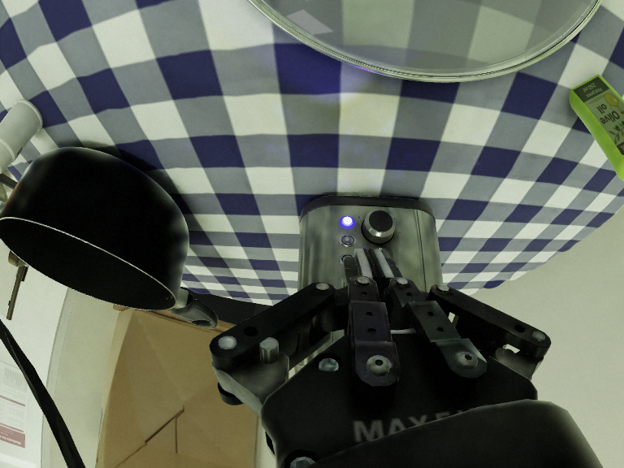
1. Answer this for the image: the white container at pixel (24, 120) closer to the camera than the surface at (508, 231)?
yes
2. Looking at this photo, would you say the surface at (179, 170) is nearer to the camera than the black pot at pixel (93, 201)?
no
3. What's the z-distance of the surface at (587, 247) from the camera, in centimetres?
44.8 centimeters
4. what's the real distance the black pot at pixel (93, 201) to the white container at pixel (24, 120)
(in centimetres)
12.6 centimeters
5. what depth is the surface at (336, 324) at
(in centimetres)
11.7 centimeters
